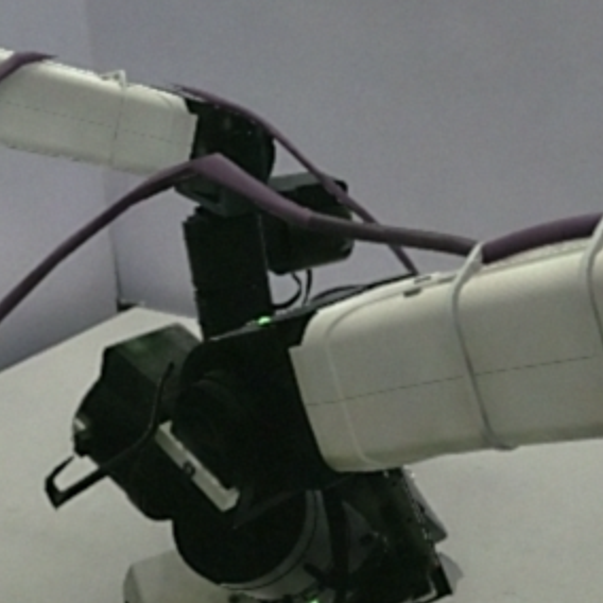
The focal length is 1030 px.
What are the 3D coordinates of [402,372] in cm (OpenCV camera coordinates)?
(3.1, 2.2, 31.3)

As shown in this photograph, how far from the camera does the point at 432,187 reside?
1167 mm

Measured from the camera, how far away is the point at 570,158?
1073mm

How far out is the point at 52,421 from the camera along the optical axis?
3.622 feet

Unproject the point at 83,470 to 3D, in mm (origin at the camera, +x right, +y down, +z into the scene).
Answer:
(-203, 161, 1002)

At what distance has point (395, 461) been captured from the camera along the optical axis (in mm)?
328

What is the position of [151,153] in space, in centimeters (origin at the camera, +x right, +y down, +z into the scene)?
(-9.4, -9.4, 69.3)

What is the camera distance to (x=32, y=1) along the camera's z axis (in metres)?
1.27

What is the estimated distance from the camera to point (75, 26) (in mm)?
1330

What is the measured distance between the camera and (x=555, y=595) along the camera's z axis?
0.78 metres

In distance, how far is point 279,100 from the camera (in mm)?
1236

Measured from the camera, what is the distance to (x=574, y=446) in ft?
3.31
